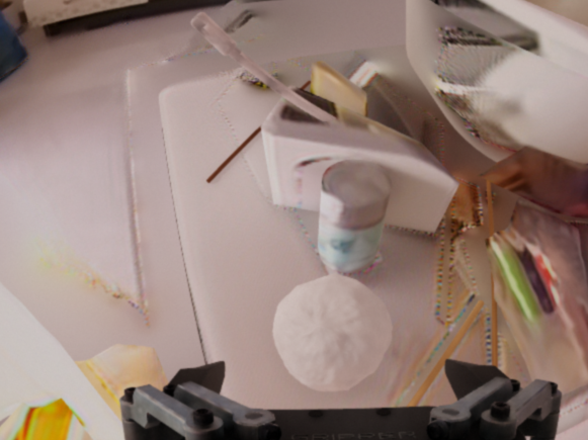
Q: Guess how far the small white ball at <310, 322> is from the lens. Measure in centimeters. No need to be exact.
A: Around 25 centimeters.
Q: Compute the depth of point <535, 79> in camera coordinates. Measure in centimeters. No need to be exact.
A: Around 28 centimeters.
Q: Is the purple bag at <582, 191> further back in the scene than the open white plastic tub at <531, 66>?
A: Yep.
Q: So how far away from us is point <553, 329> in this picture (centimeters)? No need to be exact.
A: Around 30 centimeters.
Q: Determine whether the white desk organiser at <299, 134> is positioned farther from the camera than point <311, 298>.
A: Yep.
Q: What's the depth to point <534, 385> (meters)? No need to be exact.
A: Around 0.13 meters.
